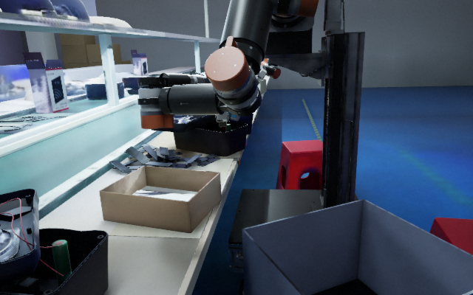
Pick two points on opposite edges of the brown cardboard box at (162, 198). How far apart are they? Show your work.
Physical span ≈ 24.6 cm
Edge pixels: (99, 193), (217, 203)
Apparent span = √((217 − 99)² + (203 − 193)²) = 118 px
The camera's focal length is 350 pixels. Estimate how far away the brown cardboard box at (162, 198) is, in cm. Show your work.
Distance = focal length × physical span ÷ apparent span = 350 × 24.6 ÷ 118 = 73.0 cm
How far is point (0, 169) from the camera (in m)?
1.115
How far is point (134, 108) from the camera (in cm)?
224.1
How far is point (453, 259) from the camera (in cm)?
84.1
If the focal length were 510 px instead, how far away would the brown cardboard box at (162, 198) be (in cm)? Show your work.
Distance = focal length × physical span ÷ apparent span = 510 × 24.6 ÷ 118 = 106.3 cm
